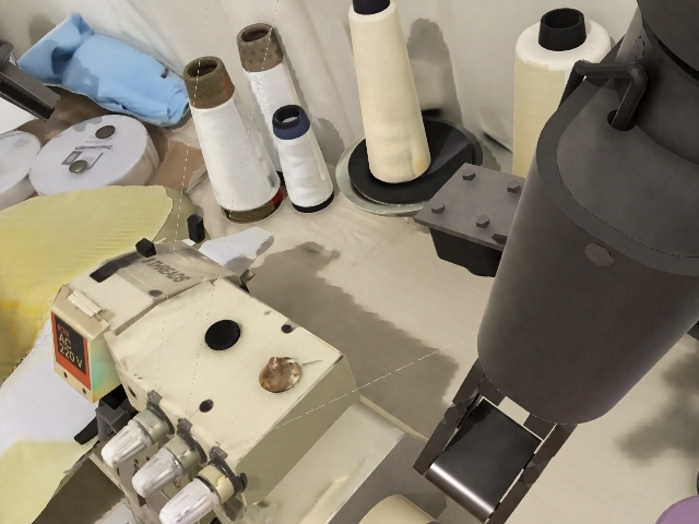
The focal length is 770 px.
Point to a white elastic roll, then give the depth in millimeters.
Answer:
(50, 167), 932 millimeters

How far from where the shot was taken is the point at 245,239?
2.258 feet

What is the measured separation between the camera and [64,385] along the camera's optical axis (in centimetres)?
60.4

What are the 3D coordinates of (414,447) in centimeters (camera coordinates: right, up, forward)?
(4.2, -11.9, 49.6)

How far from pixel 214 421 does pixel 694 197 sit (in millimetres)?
363

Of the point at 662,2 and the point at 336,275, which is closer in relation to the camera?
the point at 662,2

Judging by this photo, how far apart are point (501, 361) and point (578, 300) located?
0.045 meters

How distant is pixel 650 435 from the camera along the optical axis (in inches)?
23.23

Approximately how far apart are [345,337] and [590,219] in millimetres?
586

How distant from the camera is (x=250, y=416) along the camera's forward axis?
1.481 feet

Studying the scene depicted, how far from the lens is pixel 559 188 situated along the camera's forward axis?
136mm

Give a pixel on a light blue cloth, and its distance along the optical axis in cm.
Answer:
[80,63], 108.0 cm

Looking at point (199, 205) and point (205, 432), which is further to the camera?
point (199, 205)

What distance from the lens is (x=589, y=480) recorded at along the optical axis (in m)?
0.574

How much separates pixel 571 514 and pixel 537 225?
0.475m

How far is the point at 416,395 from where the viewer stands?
654 millimetres

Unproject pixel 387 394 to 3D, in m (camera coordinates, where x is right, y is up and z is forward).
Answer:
(0.032, -0.114, 0.660)

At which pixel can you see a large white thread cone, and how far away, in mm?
(222, 137), 774 mm

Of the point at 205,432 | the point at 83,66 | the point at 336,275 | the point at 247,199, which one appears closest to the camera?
the point at 205,432

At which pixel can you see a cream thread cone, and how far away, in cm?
(386, 93), 58.7 cm

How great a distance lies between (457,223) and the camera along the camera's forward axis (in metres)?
0.222

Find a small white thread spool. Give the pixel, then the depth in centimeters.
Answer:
(306, 187), 81.5 centimeters
